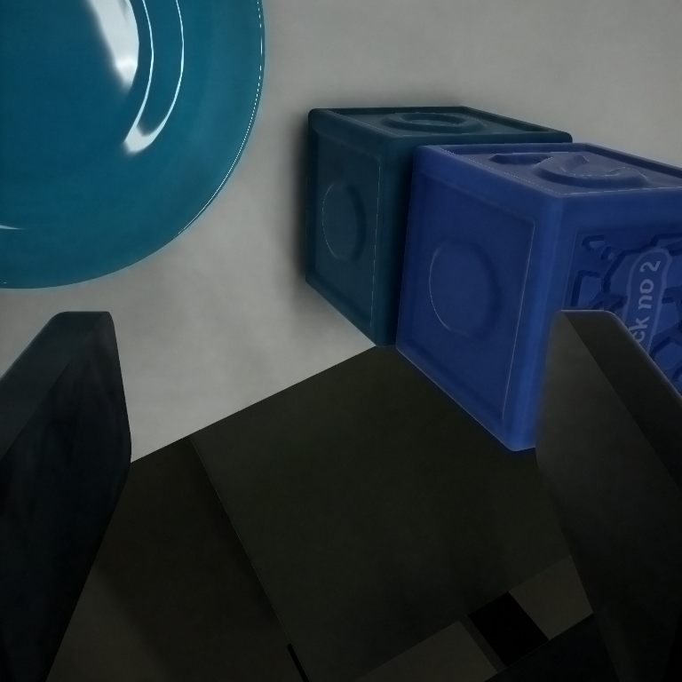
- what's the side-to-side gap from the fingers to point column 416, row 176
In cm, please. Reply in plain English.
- The side-to-side move that centers the gripper on point column 416, row 176 is 2 cm to the right.
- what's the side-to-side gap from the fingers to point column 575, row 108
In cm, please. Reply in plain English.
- The side-to-side move that centers the gripper on point column 575, row 108 is 8 cm to the right.
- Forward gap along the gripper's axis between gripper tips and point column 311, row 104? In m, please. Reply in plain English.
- Moving straight along its axis, the tool tip reaches the level of point column 311, row 104 after 0.15 m.
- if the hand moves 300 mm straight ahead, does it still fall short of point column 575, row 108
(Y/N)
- N.
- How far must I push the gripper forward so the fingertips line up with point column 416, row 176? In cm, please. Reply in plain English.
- The gripper's remaining advance to be level with point column 416, row 176 is 10 cm.
